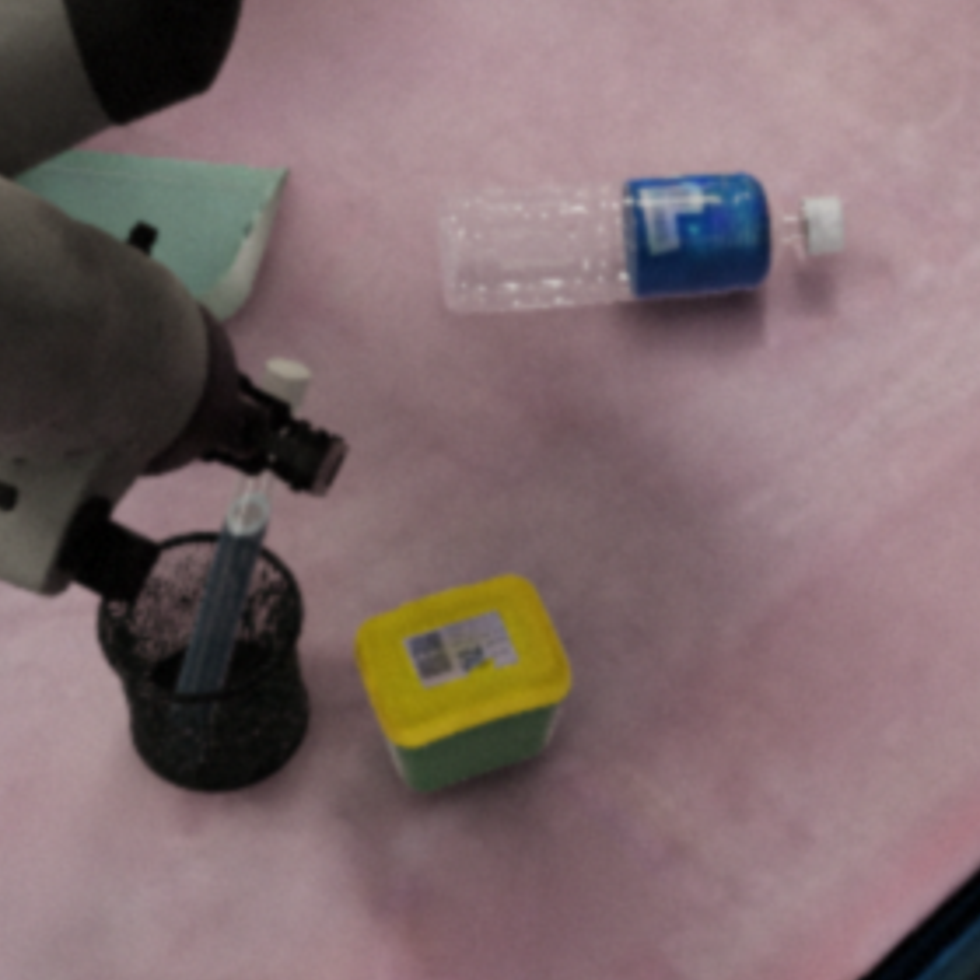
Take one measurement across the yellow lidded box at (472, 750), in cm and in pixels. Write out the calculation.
True span ≈ 7.4 cm
Opposite edges: (395, 766), (552, 734)
Span in the image = √((552 − 395)² + (766 − 734)²) = 160 px
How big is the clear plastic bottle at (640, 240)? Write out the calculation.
True span ≈ 19.4 cm
Opposite edges: (441, 252), (808, 230)
Span in the image = √((808 − 441)² + (252 − 230)²) = 368 px
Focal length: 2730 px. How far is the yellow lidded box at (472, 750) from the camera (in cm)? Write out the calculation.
Depth = focal length × true span / span in the image = 2730 × 7.4 / 160 = 126.3 cm
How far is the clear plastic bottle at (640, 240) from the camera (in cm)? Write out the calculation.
Depth = focal length × true span / span in the image = 2730 × 19.4 / 368 = 143.9 cm
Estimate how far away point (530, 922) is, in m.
1.249
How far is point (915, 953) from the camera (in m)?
1.261
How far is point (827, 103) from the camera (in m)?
1.542
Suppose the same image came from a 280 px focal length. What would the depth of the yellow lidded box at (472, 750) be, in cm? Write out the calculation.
Depth = focal length × true span / span in the image = 280 × 7.4 / 160 = 12.9 cm
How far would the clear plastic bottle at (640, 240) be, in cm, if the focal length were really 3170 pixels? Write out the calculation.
Depth = focal length × true span / span in the image = 3170 × 19.4 / 368 = 167.1 cm
